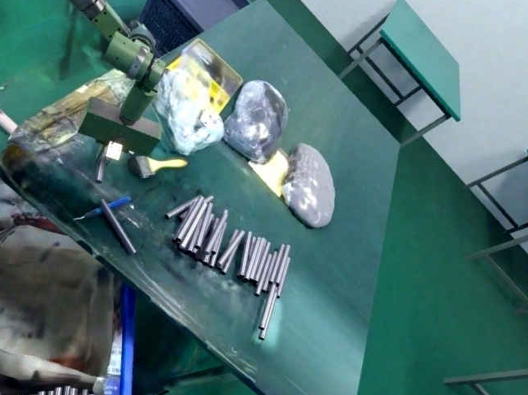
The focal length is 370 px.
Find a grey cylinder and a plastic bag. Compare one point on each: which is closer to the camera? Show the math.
Grey cylinder: at (108, 210), depth ≈ 82.6 cm
Plastic bag: at (181, 114), depth ≈ 103.6 cm
Depths: 82.6 < 103.6
Closer to the camera: grey cylinder
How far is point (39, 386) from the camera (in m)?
0.93
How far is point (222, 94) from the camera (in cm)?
130.6
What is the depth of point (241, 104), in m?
1.27
